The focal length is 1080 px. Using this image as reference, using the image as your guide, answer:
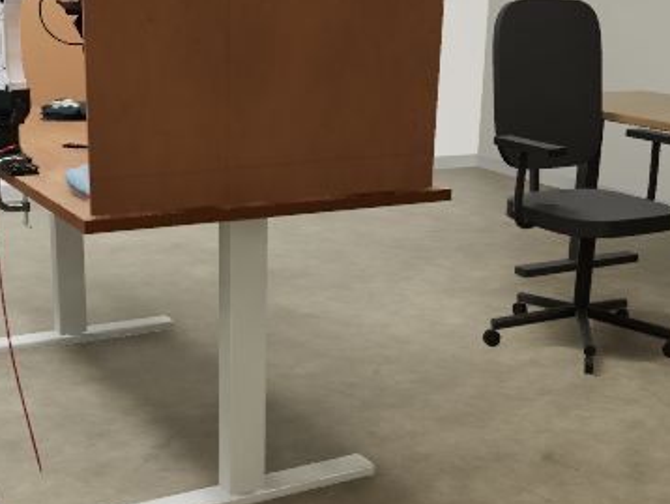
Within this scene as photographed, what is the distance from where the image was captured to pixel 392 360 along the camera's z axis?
11.284ft

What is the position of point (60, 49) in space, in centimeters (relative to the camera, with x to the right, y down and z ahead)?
(-86.8, -63.8, 349.0)

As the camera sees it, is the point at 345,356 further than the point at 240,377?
Yes

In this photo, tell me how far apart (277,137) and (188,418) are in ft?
3.554

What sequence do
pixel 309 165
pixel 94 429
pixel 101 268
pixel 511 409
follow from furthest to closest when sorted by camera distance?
1. pixel 101 268
2. pixel 511 409
3. pixel 94 429
4. pixel 309 165

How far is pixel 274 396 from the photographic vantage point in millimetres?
3116

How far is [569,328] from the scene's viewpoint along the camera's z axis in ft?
12.523

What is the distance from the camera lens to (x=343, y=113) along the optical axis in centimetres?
220.8

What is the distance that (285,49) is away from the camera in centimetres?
210.9

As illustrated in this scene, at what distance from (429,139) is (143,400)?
1232mm

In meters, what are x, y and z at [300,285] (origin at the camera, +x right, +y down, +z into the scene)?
(-0.135, 0.133, 4.243)

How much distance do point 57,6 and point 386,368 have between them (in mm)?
1531

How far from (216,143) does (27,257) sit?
2.672 meters

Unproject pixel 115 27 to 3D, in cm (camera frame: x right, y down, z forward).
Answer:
(-38.4, -39.2, 192.9)

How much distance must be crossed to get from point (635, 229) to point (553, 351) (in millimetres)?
498

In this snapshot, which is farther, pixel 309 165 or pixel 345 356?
pixel 345 356

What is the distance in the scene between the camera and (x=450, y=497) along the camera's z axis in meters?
2.529

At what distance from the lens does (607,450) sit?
2.815 metres

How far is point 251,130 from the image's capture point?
211.1 centimetres

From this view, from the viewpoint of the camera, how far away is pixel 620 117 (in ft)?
12.646

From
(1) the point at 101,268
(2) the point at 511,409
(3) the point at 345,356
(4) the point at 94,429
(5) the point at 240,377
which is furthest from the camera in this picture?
(1) the point at 101,268

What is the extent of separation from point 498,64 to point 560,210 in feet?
1.713

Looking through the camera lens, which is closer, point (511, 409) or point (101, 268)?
point (511, 409)
